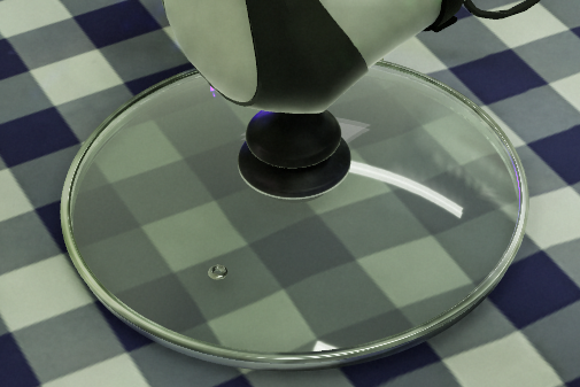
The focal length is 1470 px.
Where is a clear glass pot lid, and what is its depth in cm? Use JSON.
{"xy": [241, 256], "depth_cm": 72.4}
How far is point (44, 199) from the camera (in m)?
0.792
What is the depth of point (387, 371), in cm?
70.4
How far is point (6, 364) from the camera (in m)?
0.707
